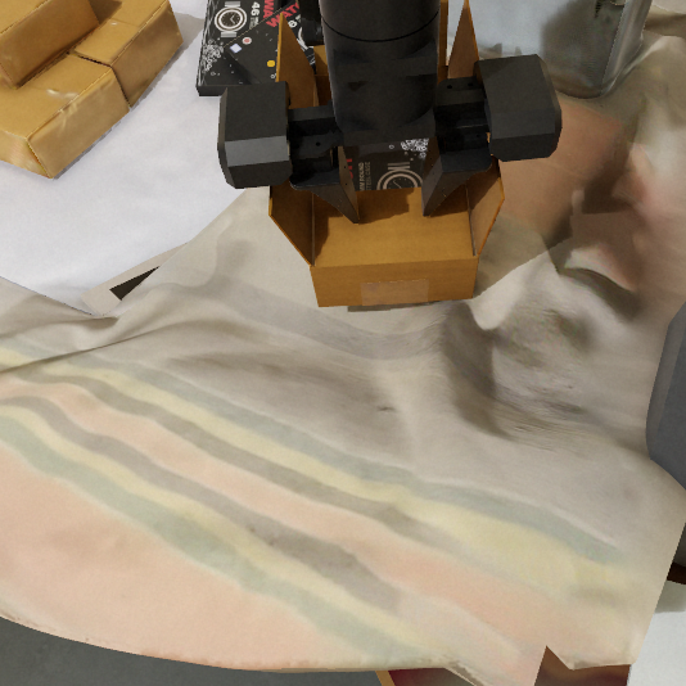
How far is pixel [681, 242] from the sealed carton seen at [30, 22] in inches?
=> 24.8 in
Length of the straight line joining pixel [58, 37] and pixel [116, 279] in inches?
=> 11.5 in
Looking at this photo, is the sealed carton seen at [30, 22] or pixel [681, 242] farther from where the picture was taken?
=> the sealed carton seen at [30, 22]
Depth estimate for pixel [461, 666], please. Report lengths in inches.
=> 12.7 in
